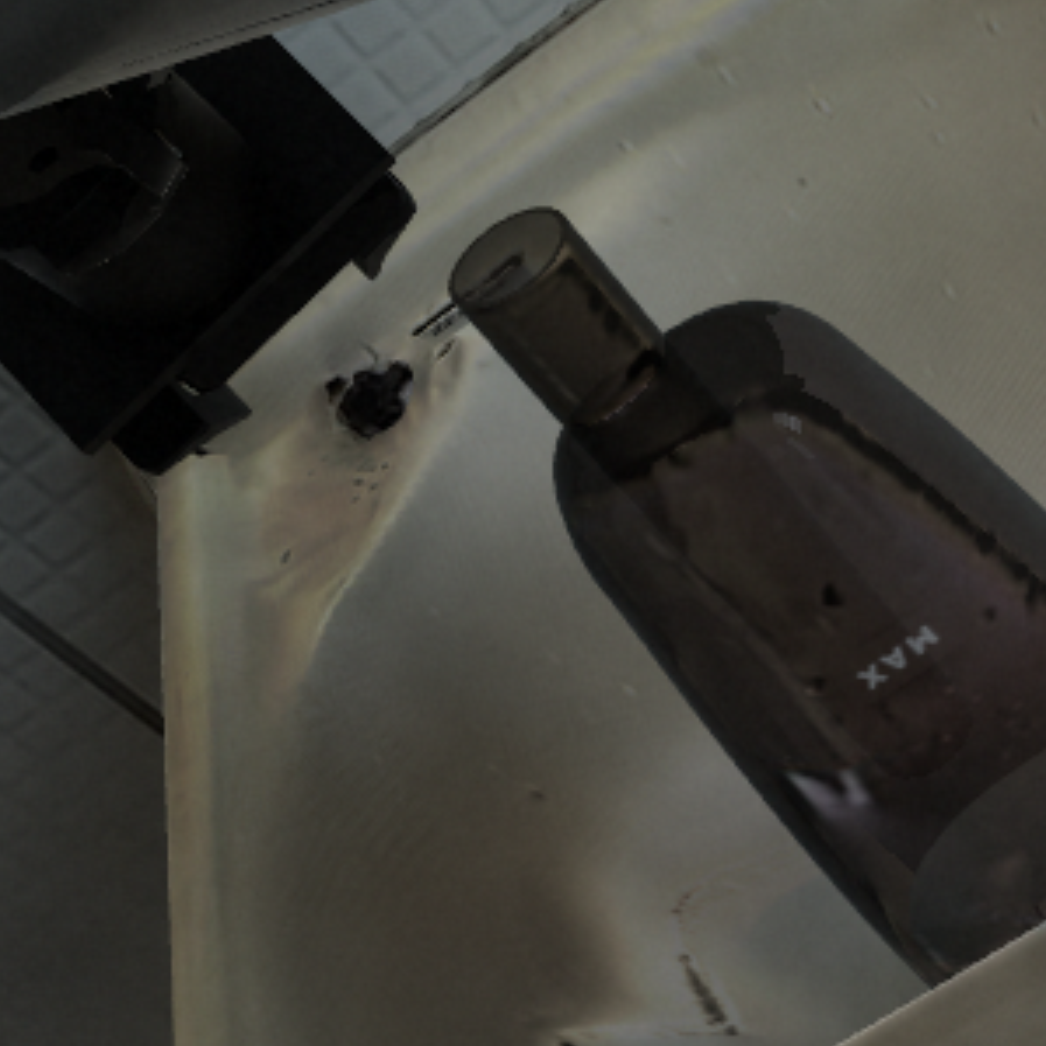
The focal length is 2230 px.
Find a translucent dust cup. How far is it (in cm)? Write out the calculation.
Position in the image: (816, 578)
Edge pixels: (669, 678), (963, 433)
Apparent size = √((963 − 669)² + (678 − 433)²) = 383 px
Physical size ≈ 9.5 cm
Distance = focal length × physical size / apparent size = 2230 × 9.5 / 383 = 55.3 cm
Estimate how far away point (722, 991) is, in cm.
66.5
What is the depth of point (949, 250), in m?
0.746
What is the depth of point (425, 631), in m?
0.668
